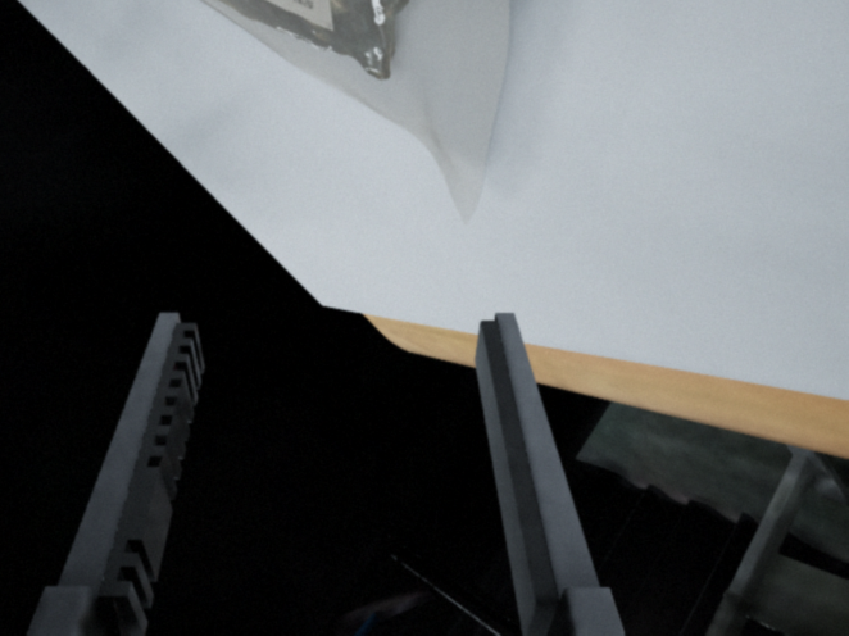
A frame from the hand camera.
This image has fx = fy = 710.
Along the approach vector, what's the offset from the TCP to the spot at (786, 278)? roughly 61 mm
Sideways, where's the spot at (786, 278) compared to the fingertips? 130 mm to the right
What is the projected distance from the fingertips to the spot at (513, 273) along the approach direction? roughly 147 mm
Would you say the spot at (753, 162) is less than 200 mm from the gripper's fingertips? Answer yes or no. yes
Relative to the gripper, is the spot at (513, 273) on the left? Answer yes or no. no
